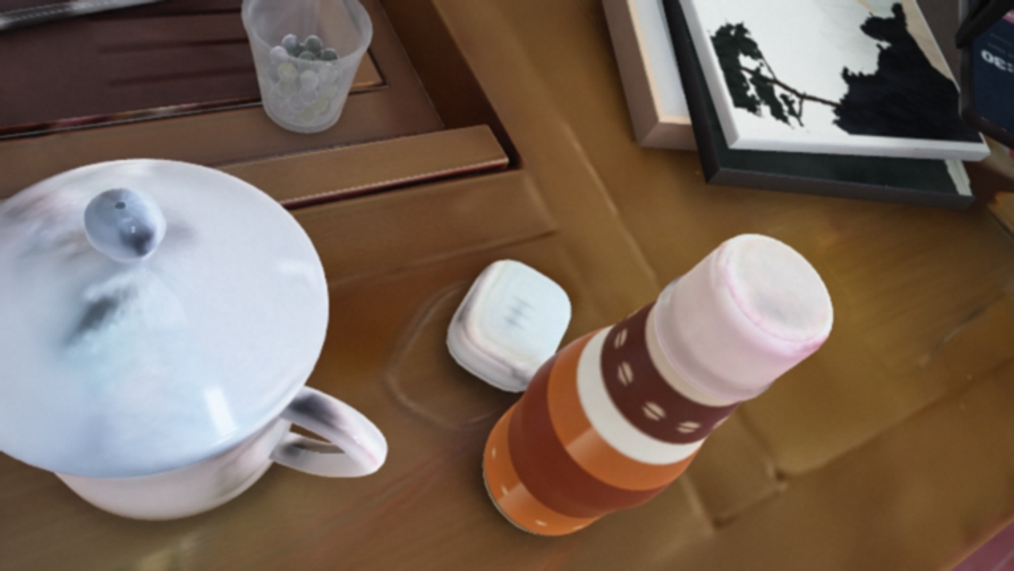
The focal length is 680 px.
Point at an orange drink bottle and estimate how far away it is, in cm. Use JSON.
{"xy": [618, 406], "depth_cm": 19.2}
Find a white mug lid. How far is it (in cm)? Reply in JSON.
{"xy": [144, 356], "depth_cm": 16.3}
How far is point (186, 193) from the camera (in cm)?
18.9
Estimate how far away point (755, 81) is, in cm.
40.4
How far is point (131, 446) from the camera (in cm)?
16.4
